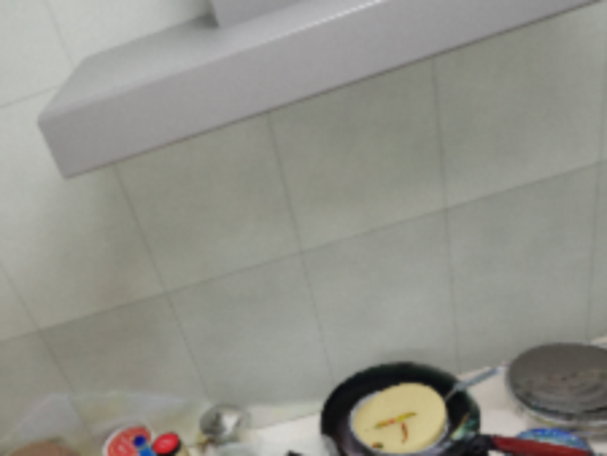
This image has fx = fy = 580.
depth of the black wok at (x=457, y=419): 1.22 m
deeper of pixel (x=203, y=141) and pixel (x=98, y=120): Pixel (x=203, y=141)
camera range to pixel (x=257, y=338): 1.32 m
